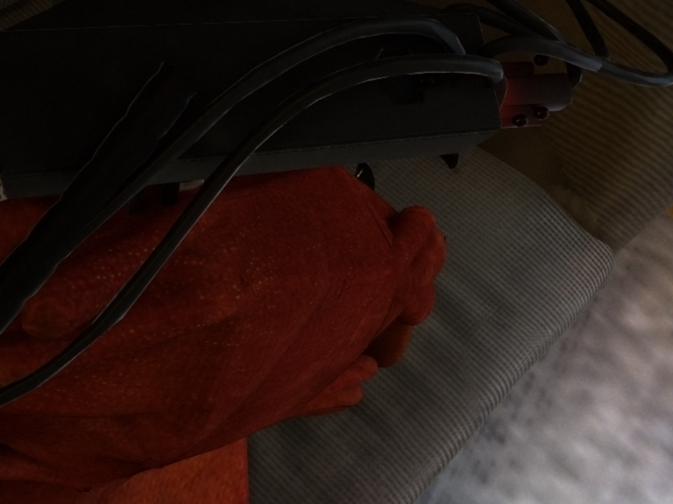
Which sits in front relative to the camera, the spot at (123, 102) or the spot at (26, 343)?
The spot at (123, 102).

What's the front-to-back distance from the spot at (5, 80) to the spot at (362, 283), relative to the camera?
About 10.0 inches.

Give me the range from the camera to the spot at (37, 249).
About 7.1 inches.

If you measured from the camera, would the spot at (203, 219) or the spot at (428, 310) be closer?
The spot at (203, 219).

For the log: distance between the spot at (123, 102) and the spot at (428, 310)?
About 15.8 inches.

